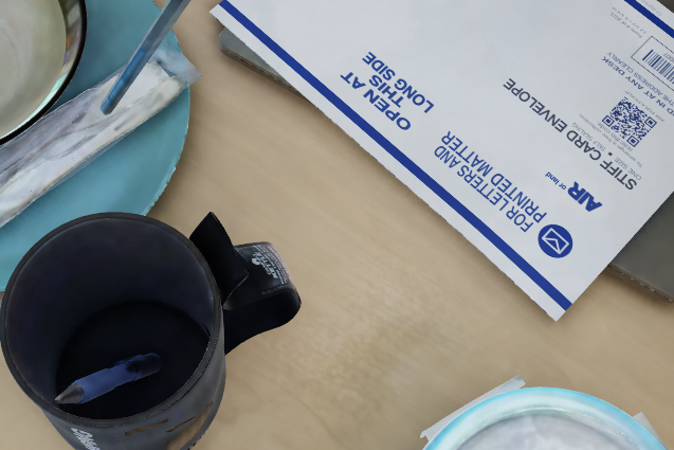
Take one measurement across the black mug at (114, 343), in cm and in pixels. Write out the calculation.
Actual span ≈ 12.3 cm
Edges: (53, 425), (214, 213)
Span in the image = √((214 − 53)² + (425 − 213)²) = 266 px
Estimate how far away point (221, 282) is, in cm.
52.1
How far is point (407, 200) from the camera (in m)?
0.731
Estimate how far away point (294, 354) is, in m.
0.681
